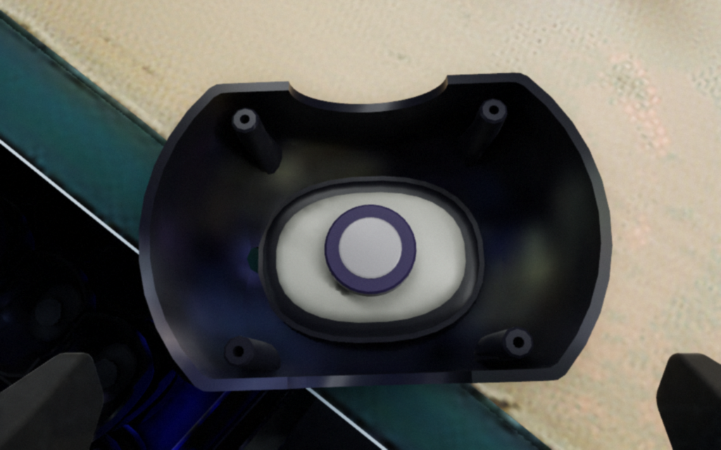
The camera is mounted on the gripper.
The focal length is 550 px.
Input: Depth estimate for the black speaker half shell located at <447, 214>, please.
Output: 0.131m
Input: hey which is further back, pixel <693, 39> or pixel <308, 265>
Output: pixel <693, 39>
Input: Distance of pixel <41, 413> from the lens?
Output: 0.069m
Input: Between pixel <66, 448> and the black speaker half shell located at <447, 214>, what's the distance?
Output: 0.089m
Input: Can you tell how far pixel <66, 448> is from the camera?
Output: 0.075m
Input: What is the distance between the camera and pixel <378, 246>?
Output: 0.121m
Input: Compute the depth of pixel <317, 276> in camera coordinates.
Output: 0.125m
